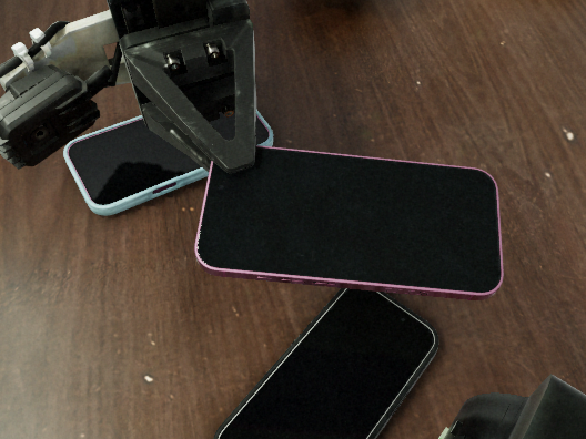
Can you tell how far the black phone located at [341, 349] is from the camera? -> approx. 40.0 centimetres
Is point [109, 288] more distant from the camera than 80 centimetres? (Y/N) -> N
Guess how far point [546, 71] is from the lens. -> approx. 58.1 centimetres
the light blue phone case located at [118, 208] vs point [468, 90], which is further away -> point [468, 90]
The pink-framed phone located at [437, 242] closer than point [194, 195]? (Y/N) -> Y
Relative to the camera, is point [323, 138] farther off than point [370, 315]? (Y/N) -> Y
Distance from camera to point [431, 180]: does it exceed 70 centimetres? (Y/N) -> N
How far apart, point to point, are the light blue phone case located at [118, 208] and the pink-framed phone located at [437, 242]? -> approx. 25.8 centimetres
